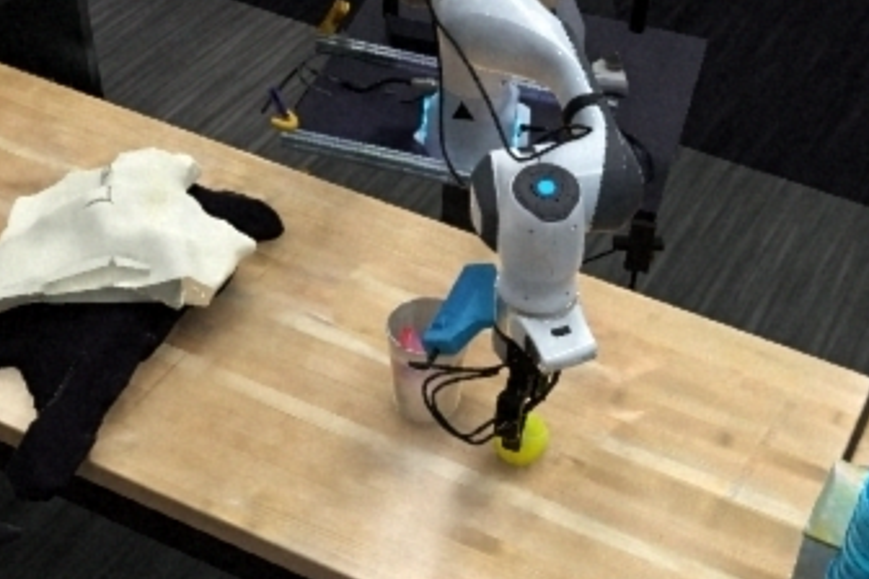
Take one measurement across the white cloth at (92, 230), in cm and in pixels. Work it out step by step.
Actual span: about 30.4 cm
Opposite edges: (0, 233), (232, 226)
Apparent span = sqrt((232 - 0)^2 + (233 - 226)^2) = 232 px
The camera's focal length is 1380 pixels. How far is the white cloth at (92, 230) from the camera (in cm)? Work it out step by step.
Depth = focal length * actual span / apparent span = 1380 * 30.4 / 232 = 180.8 cm
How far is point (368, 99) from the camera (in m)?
2.301
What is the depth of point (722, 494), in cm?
162.6
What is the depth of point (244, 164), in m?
2.001
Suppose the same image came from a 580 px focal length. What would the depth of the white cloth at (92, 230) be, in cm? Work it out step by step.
Depth = focal length * actual span / apparent span = 580 * 30.4 / 232 = 76.0 cm
